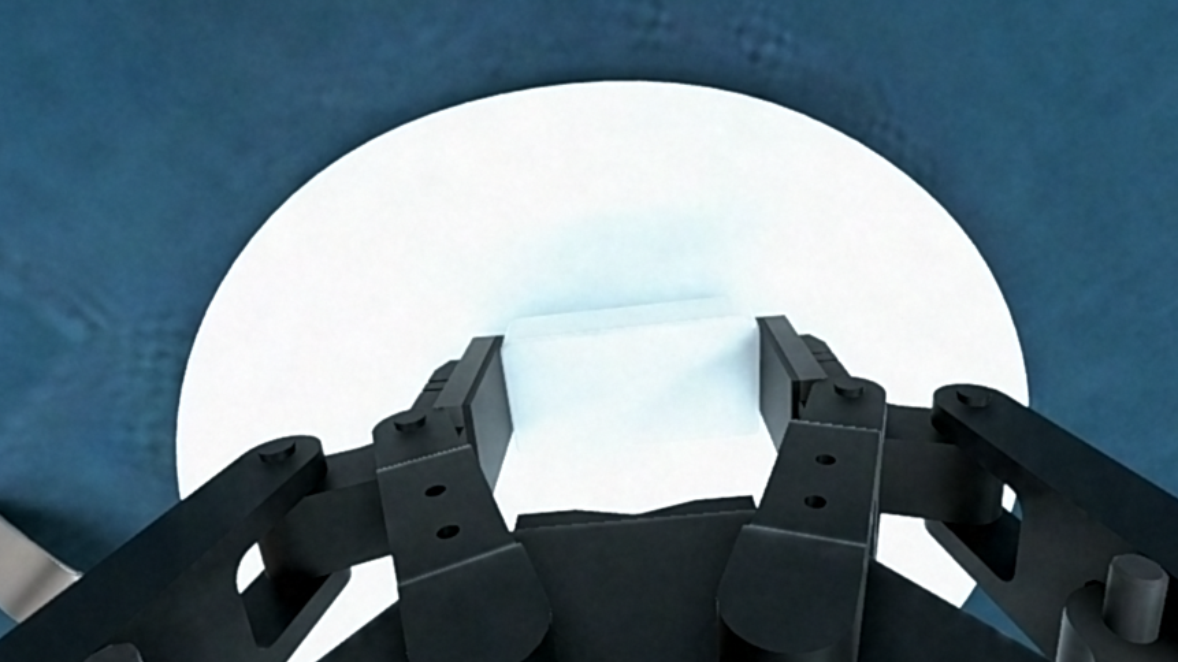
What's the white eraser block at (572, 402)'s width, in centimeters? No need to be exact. 3
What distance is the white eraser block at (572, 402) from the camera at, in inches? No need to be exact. 6
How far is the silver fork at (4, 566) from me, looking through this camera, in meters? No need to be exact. 0.17
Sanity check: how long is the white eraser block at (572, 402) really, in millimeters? 55
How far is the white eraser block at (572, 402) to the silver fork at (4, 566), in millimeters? 150
